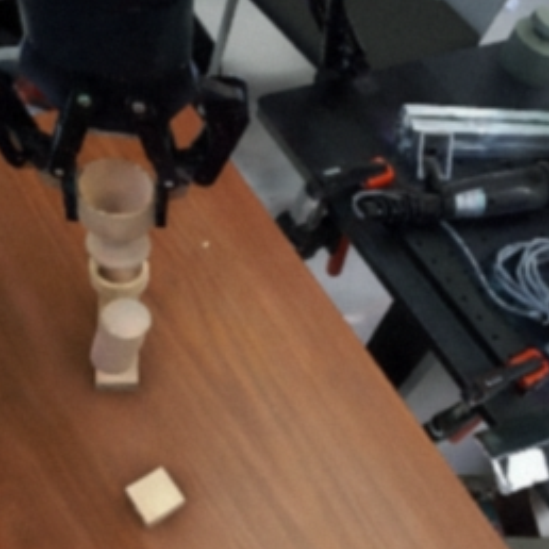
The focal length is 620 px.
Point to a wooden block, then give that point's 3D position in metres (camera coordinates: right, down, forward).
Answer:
(152, 494), at (-0.083, 0.151, 0.411)

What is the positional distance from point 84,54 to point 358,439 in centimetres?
32.9

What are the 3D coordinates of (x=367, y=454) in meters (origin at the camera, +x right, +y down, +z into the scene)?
(0.074, 0.145, 0.475)

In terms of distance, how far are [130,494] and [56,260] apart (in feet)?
0.692

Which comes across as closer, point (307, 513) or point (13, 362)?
point (307, 513)

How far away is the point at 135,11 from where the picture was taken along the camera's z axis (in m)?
0.277

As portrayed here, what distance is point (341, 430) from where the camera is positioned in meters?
0.483

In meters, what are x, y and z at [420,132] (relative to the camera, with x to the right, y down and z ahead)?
(0.160, -0.148, 0.692)

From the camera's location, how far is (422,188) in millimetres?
700

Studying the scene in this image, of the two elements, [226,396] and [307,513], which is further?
[226,396]

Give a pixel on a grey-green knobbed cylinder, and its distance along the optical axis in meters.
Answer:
[535,67], 0.864 meters

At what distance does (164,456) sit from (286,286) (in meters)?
0.189

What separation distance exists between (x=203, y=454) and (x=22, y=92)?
1.220m

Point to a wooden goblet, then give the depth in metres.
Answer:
(101, 198), 0.418 metres

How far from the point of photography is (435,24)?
1.438 m

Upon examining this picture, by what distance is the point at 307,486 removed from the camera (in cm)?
45.0

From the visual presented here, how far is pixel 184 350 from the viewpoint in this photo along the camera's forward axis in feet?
1.641

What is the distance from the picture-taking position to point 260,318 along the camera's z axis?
1.747 ft

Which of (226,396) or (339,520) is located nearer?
(339,520)

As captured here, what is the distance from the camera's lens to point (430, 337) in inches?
23.58
